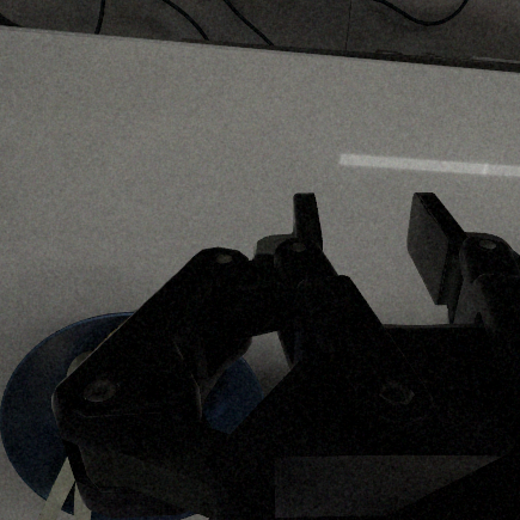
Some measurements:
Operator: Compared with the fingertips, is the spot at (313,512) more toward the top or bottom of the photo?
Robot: bottom
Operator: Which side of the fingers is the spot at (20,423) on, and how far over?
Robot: left: 7.9 inches
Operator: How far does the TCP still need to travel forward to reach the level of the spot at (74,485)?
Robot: 3.2 inches
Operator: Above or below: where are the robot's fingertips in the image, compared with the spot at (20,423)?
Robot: above
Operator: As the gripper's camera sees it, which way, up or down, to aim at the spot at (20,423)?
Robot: down
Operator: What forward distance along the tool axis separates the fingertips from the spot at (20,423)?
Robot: 3.4 inches
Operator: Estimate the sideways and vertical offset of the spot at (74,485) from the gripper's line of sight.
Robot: left: 6.9 inches and down: 9.8 inches
